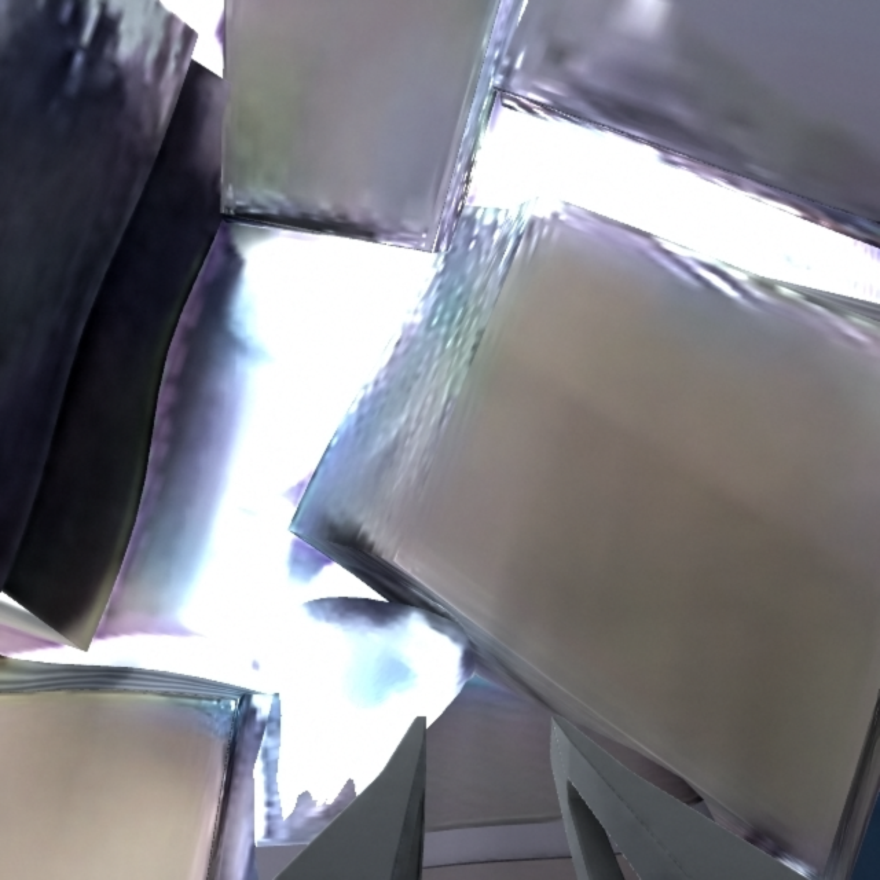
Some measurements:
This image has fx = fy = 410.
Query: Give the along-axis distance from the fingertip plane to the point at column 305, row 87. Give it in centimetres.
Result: Approximately 9.8 centimetres.
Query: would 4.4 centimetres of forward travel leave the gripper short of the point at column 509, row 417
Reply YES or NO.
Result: YES
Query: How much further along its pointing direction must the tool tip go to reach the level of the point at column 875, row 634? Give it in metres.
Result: 0.039 metres ahead.
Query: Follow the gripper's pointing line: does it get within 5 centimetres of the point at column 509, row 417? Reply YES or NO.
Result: NO
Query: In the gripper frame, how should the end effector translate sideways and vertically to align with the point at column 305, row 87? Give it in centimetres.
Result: Move the gripper 7.9 centimetres to the left and 24.9 centimetres up.
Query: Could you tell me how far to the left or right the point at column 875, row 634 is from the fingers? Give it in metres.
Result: From here, 0.153 metres to the right.
